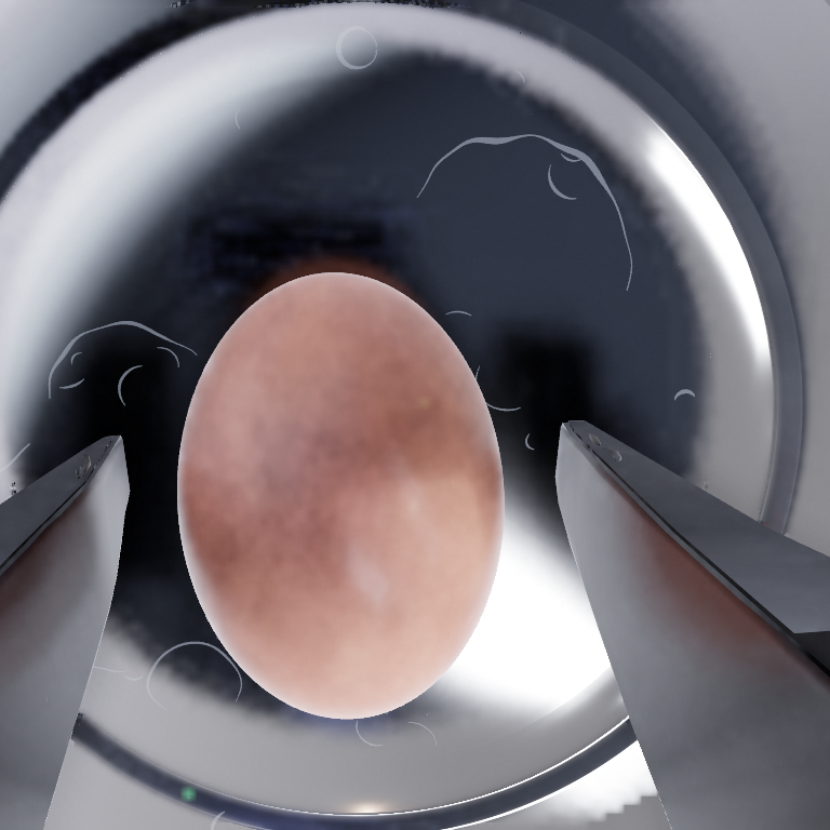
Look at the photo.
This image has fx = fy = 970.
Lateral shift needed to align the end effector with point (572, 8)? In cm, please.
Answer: 3.2 to the right
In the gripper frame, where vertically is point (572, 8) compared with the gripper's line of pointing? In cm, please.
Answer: 5.7 up
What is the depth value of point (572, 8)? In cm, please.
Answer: 13.5
